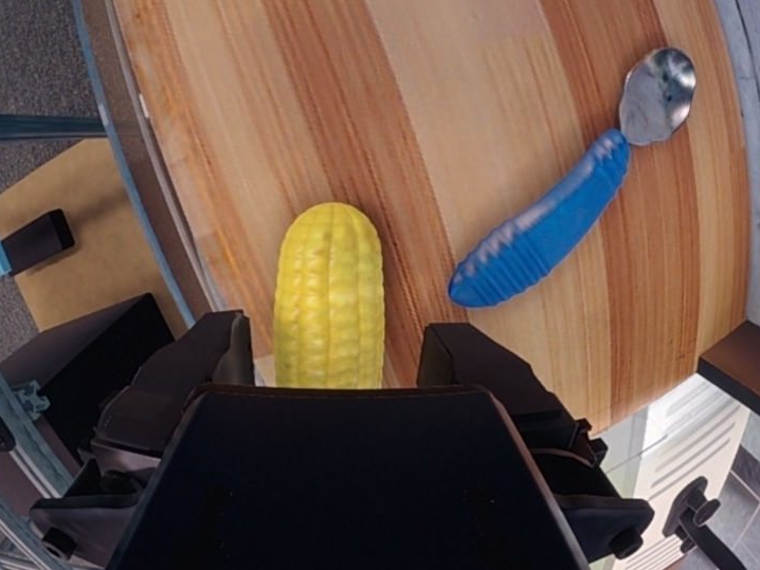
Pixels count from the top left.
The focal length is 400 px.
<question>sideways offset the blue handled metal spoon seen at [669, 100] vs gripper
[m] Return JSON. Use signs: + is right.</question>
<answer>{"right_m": 0.126}</answer>
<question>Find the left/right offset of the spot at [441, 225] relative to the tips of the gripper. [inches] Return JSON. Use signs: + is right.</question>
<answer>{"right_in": 1.2}</answer>
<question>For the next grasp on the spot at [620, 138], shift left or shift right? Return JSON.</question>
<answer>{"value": "right"}</answer>
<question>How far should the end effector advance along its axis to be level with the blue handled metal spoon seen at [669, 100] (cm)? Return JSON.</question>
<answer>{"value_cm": 2.8}</answer>
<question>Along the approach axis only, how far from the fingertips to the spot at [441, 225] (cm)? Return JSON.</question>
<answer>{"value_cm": 2.9}</answer>
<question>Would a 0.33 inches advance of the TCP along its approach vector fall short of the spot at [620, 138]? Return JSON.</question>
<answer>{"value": true}</answer>
